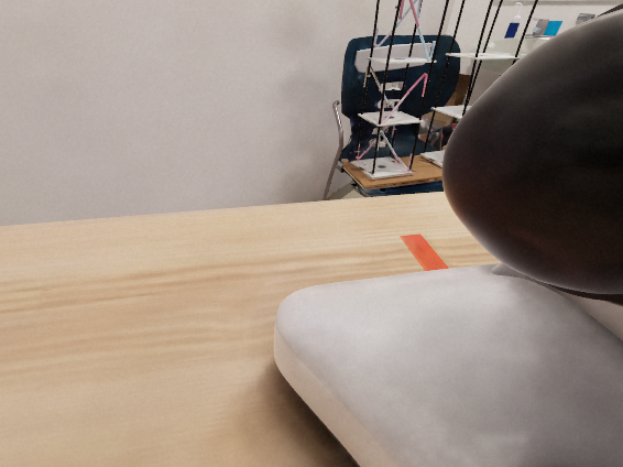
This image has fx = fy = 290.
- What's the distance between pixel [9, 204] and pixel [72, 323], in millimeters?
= 588
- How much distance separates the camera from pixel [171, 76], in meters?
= 0.676
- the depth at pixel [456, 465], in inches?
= 3.3
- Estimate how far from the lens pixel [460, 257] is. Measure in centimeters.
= 22.8
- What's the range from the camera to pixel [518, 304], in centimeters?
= 11.3
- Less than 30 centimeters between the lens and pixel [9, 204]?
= No.
